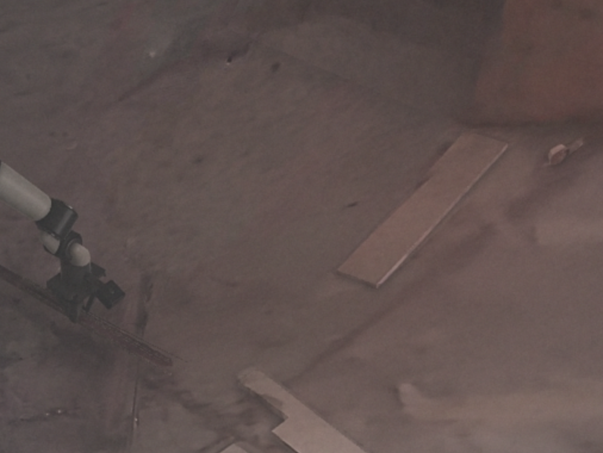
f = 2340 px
range to the long dark grooved strip @ (x=82, y=320) ... 14.6 feet.
point (x=435, y=76) vs point (x=283, y=436) closest ... Point (x=283, y=436).
point (x=505, y=5) camera depth ... 16.6 feet.
distance from camera to point (x=546, y=11) ... 16.5 feet.
direct distance the long dark grooved strip @ (x=82, y=320)–point (x=546, y=11) ... 4.2 feet.
range point (x=435, y=76) to point (x=379, y=268) ... 2.1 feet.
camera range to point (x=393, y=22) ... 17.0 feet.
